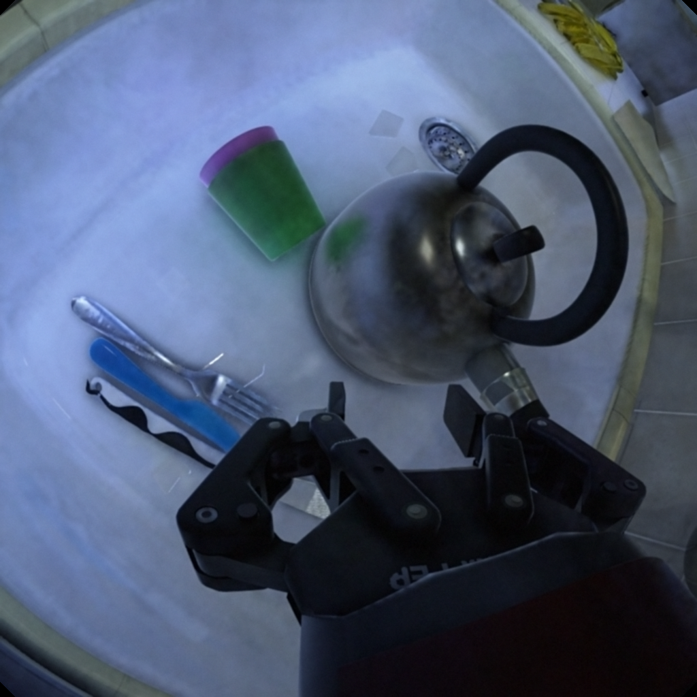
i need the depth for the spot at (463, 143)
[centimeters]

40.2 cm.

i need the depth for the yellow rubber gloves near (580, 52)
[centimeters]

26.4 cm.

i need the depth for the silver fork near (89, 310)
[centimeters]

22.4 cm.

